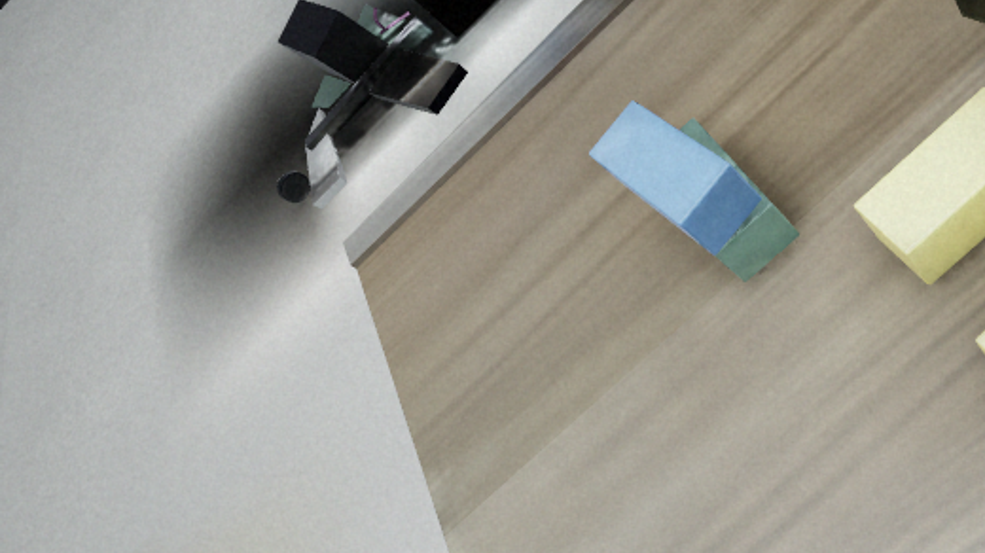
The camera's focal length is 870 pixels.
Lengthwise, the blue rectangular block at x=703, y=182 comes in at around 66mm.
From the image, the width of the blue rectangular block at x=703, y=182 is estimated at 29mm.
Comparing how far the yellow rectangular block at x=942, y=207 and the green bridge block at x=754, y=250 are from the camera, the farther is the green bridge block.
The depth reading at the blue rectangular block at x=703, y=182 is 309mm.
